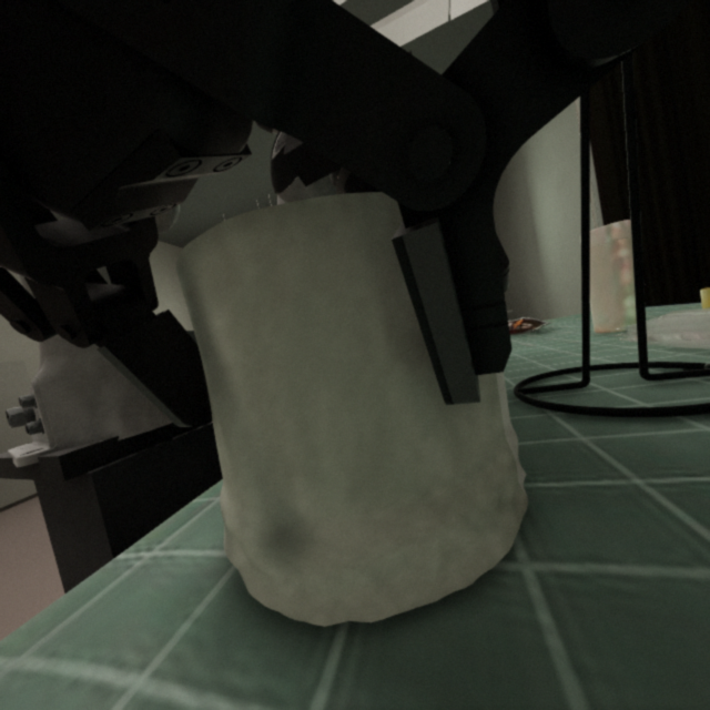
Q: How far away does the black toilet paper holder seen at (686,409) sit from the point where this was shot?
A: Depth: 13.5 cm.
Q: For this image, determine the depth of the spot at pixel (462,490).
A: I'd say 7.6 cm.
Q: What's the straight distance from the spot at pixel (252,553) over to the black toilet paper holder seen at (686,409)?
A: That's roughly 20.4 cm.
